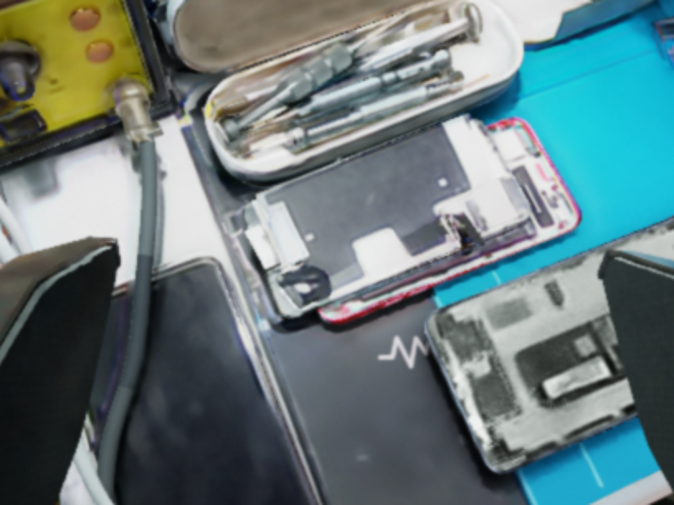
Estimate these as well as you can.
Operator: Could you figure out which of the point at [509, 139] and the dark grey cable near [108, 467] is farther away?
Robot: The point at [509, 139].
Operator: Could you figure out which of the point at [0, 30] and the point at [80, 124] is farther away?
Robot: The point at [80, 124].
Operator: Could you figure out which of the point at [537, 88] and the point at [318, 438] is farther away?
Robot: The point at [537, 88].
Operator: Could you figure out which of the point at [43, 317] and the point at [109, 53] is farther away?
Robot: The point at [109, 53].
